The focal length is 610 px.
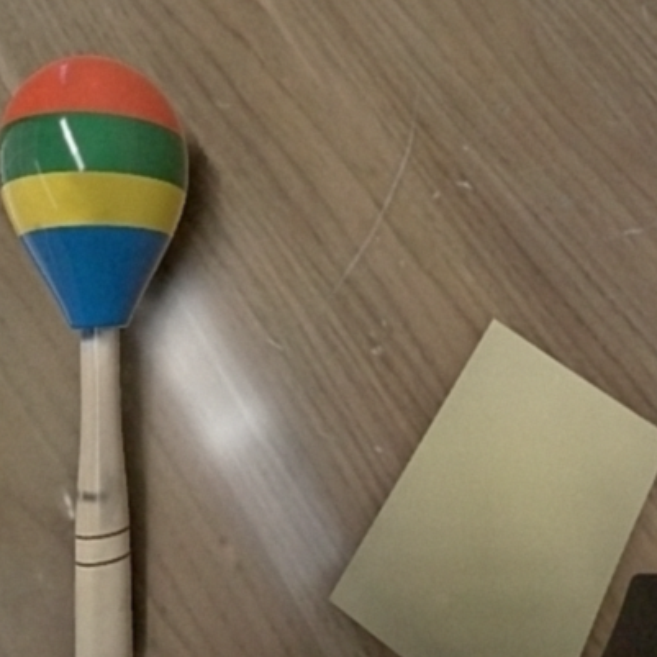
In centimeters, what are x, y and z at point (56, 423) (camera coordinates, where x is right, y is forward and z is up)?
(-9.2, 21.3, -3.1)

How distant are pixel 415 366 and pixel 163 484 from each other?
0.09 meters

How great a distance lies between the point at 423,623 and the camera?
198 millimetres

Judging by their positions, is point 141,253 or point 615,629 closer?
point 615,629

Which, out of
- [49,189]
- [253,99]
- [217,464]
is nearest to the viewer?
[49,189]

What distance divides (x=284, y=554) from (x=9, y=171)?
0.15m

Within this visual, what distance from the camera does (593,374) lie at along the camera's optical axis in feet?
0.71

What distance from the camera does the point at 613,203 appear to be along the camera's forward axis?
22.9 cm

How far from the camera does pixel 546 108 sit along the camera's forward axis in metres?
0.23

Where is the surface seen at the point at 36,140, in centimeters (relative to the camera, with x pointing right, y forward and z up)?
(-8.3, 16.9, 5.4)

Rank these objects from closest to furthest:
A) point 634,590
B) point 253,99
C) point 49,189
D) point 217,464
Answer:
point 634,590
point 49,189
point 217,464
point 253,99

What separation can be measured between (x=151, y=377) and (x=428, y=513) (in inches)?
4.10

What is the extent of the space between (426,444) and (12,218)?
0.489 ft

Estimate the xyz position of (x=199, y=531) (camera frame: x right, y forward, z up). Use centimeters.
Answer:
(-4.2, 20.8, -6.5)

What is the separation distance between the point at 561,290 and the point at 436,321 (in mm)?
49

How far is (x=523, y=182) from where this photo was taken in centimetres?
23.0

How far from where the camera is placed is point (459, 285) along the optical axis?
0.730ft

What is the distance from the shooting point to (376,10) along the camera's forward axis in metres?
0.24

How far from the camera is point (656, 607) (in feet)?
0.15

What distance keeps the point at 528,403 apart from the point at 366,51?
15.2cm

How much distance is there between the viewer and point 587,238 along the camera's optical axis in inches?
8.90

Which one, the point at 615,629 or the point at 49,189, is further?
the point at 49,189

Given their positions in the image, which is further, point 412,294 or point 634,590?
point 412,294
